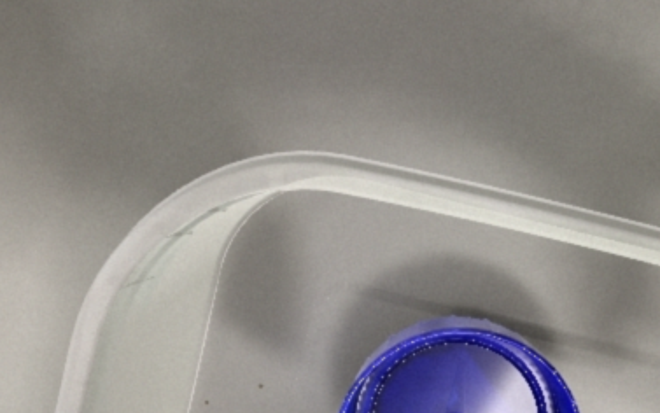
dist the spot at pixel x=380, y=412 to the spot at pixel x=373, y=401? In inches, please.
0.1
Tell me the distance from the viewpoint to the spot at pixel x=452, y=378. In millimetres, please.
146
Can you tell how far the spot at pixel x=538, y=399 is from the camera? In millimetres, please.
144
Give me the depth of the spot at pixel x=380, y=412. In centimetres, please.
14.8
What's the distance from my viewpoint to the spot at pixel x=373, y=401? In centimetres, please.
14.7
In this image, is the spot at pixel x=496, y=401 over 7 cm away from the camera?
yep
